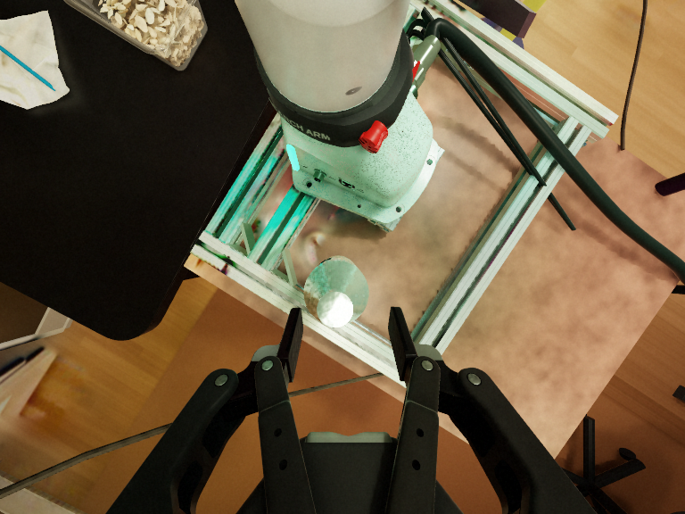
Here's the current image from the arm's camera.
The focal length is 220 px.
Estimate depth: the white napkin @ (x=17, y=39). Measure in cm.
39 centimetres from the camera.
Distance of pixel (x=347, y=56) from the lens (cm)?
It's 13 centimetres away.
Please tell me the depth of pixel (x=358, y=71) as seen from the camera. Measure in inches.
6 inches or so.
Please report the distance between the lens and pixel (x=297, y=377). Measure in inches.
I'd estimate 45 inches.
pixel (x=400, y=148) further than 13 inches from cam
Nope.
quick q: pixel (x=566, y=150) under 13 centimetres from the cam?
Nope.
